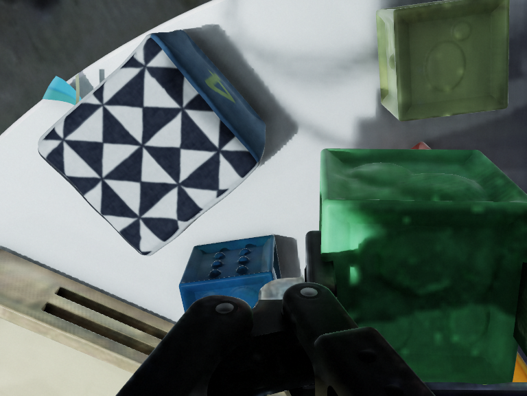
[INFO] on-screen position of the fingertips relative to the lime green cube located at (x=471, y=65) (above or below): below
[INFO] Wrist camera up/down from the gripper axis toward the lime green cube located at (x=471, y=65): up
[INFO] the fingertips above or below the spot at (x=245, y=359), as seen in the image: above
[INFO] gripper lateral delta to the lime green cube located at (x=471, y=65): right: 2.0 inches
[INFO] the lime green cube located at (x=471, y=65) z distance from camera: 10.4 inches
